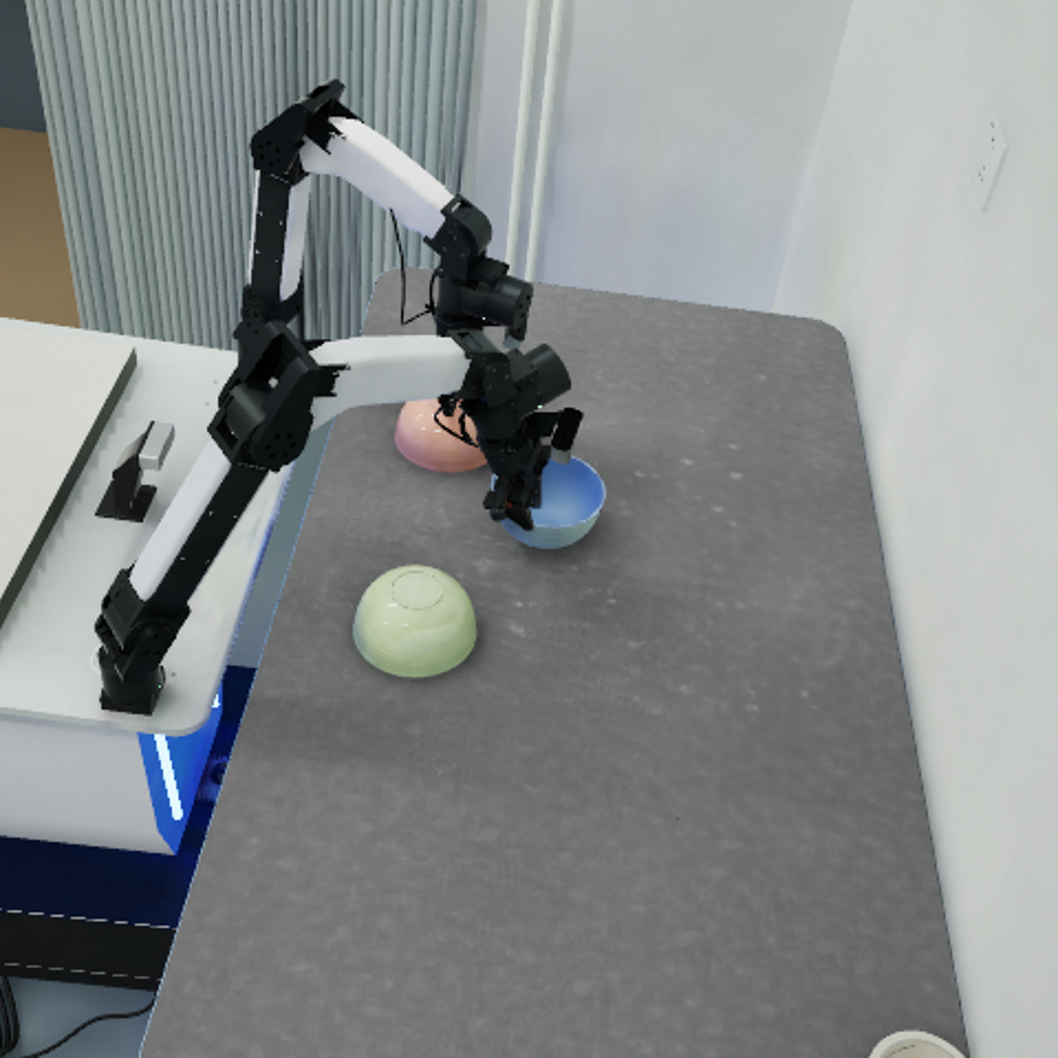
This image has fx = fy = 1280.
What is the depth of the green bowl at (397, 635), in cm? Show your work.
Physical size ~ 14.0 cm
Edge pixels: (355, 621), (475, 621)
Size in the image = 475 - 355 = 120 px
Distance from the camera = focal length * physical size / size in the image = 1280 * 14.0 / 120 = 149.3 cm
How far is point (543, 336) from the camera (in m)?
2.003
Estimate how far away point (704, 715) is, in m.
1.492
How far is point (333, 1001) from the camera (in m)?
1.198
